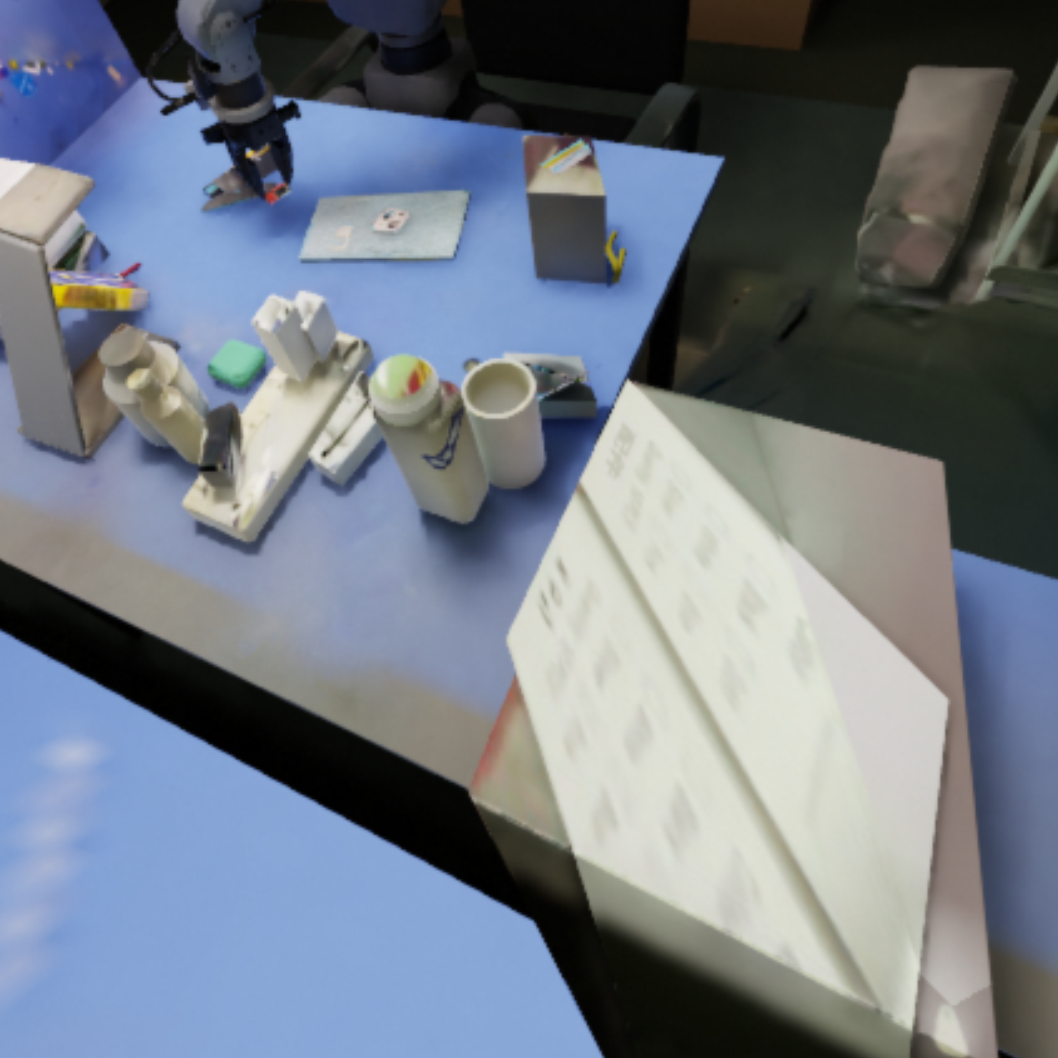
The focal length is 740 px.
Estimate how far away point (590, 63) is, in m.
1.400
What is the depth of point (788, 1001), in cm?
33.6
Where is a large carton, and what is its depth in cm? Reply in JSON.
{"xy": [658, 846], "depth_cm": 37.5}
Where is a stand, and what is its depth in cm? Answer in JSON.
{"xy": [61, 409], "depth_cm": 68.8}
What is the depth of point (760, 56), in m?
2.040
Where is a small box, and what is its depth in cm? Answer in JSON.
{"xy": [580, 239], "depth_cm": 68.6}
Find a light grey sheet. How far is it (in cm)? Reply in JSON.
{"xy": [439, 221], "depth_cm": 80.2}
